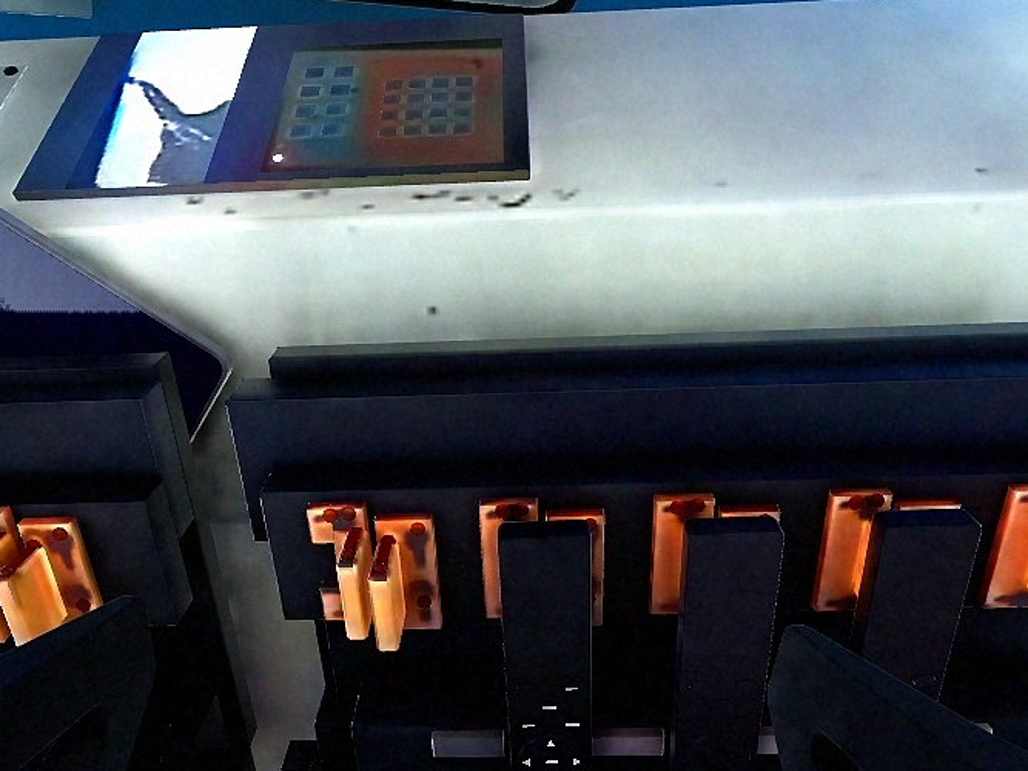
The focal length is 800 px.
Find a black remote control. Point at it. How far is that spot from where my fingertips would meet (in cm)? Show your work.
Where the fingertips would meet: pixel (467, 645), depth ≈ 11.4 cm
Black remote control: pixel (534, 605), depth ≈ 30.3 cm
Forward = object depth − fingertip depth = 30.3 − 11.4 = 18.9 cm
Right of the fingertips ≈ 1.9 cm
Down from the fingertips ≈ 3.3 cm
Straight-line distance = √(forward² + right² + down²) = √(18.9² + 1.9² + 3.3²) = 19.3 cm
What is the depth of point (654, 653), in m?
0.38
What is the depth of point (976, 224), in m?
0.36
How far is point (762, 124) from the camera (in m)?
0.40
